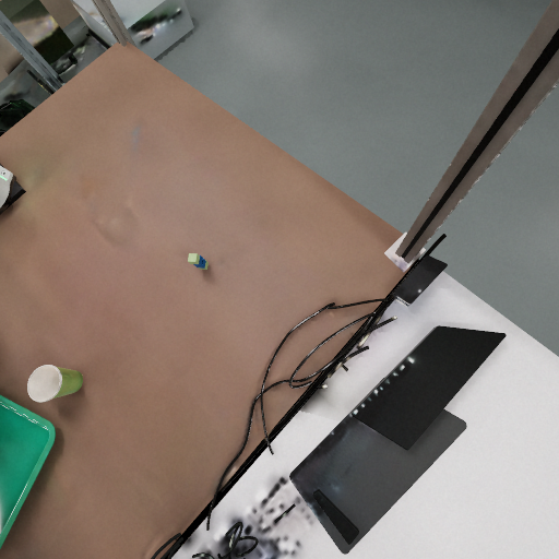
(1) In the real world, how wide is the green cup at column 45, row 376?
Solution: 7.3cm
